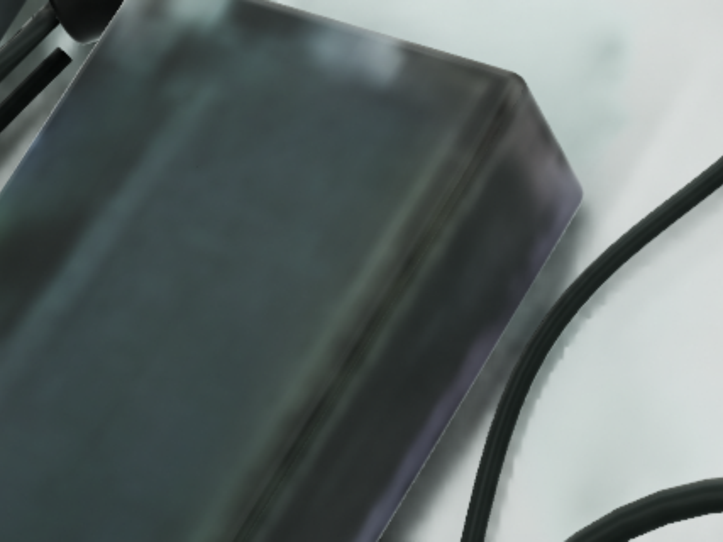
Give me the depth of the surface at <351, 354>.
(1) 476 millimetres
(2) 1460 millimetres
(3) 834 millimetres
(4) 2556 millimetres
(1) 476 millimetres
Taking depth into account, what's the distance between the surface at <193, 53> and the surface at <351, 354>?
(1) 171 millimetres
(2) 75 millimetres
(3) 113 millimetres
(2) 75 millimetres
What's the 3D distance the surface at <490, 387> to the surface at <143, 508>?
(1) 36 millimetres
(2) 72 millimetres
(2) 72 millimetres
